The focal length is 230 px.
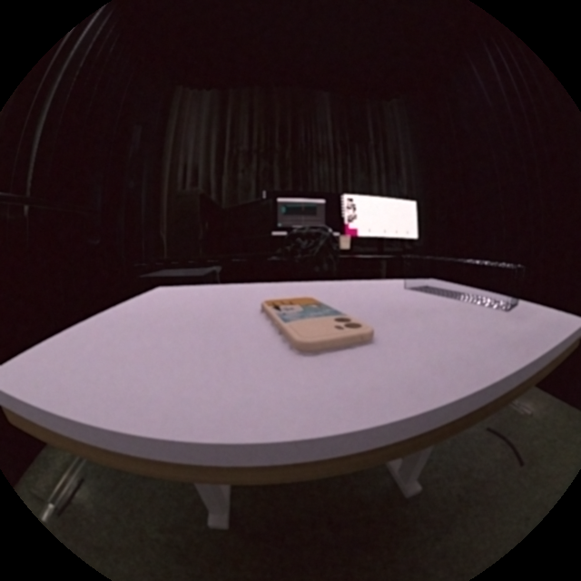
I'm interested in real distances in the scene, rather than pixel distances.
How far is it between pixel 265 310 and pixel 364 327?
13.3 centimetres

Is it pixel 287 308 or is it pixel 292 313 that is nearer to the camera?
pixel 292 313

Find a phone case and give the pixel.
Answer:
[317, 320]

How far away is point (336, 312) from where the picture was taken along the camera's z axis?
0.265m

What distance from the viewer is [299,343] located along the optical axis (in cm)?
18.8

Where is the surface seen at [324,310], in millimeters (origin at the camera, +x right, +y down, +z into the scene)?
(41, 23, 278)

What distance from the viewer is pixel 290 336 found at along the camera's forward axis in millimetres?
201

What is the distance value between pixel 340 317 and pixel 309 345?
0.072 metres

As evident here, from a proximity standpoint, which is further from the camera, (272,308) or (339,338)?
(272,308)

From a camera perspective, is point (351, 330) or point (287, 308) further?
point (287, 308)

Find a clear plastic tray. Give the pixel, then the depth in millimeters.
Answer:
(433, 274), 396 millimeters

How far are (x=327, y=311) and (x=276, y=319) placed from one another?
62 mm

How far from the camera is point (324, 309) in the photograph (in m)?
0.282

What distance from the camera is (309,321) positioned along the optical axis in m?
0.231

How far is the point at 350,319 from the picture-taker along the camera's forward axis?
0.776ft

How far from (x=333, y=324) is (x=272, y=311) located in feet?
0.268

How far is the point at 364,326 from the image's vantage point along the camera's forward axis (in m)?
0.213

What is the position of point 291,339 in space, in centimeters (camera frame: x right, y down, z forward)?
(0.1, 4.2, 19.7)

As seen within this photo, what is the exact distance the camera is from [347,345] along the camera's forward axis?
0.197 m
